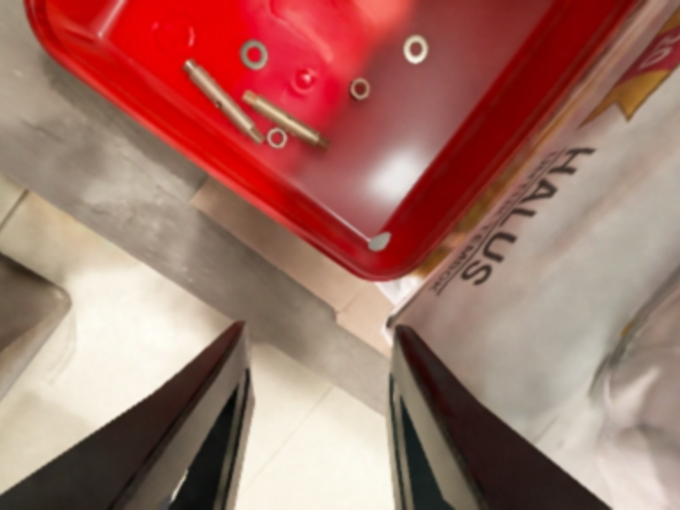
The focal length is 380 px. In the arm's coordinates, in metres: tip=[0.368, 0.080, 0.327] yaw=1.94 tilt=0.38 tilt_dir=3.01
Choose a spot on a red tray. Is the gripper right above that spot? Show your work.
Red tray: pixel (427, 110)
Spot straight below the gripper: (275, 212)
Offset right in the picture ≈ 0.100 m
Offset up in the picture ≈ 0.081 m
Picture right, in the arm's axes = (cos(yaw), sin(yaw)) = (cos(1.94), sin(1.94)) = (-0.361, 0.933)
Picture up, in the arm's axes = (-sin(yaw), cos(yaw)) = (-0.933, -0.361)
Move = offset right × picture right + offset up × picture up = 0.100 × (-0.361, 0.933) + 0.081 × (-0.933, -0.361) = (-0.112, 0.064) m
Goal = tip + move = (0.368, 0.080) + (-0.112, 0.064) = (0.256, 0.144) m
Distance to move = √((-0.112)² + 0.064²) = 0.129 m
Lined up (within 0.02 m)? 0.129 ≥ 0.02, so no
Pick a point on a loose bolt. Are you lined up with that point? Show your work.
Loose bolt: pixel (229, 112)
Spot straight below the gripper: (275, 212)
Offset right in the picture ≈ -0.030 m
Offset up in the picture ≈ 0.074 m
Picture right, in the arm's axes = (cos(yaw), sin(yaw)) = (cos(1.94), sin(1.94)) = (-0.361, 0.933)
Picture up, in the arm's axes = (-sin(yaw), cos(yaw)) = (-0.933, -0.361)
Move = offset right × picture right + offset up × picture up = -0.030 × (-0.361, 0.933) + 0.074 × (-0.933, -0.361) = (-0.058, -0.055) m
Goal = tip + move = (0.368, 0.080) + (-0.058, -0.055) = (0.310, 0.025) m
Distance to move = √((-0.058)² + (-0.055)²) = 0.080 m
Lined up (within 0.02 m)? 0.080 ≥ 0.02, so no
